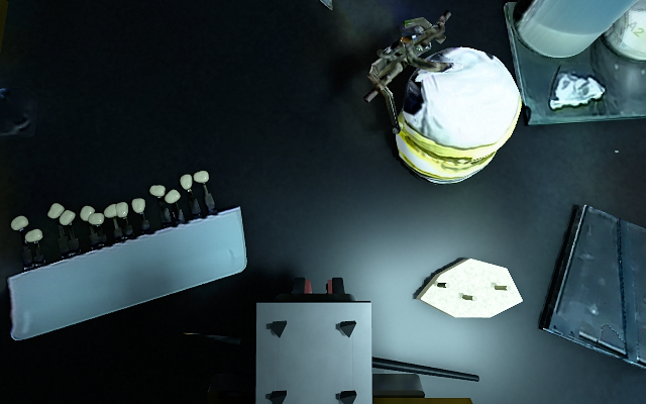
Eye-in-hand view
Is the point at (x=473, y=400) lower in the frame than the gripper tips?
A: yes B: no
A
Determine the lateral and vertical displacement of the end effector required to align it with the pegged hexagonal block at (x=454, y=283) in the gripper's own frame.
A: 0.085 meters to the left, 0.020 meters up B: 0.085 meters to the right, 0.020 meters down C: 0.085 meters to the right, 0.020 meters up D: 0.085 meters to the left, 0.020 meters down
B
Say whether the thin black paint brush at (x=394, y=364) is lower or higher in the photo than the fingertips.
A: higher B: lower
B
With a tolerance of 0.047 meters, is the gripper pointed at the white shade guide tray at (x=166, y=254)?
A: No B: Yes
A
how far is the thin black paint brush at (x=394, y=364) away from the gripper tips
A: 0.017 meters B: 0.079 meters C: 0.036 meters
B
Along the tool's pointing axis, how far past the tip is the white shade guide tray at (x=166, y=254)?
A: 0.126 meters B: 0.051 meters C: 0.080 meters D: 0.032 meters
B
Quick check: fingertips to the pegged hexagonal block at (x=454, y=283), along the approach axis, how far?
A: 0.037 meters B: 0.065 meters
A
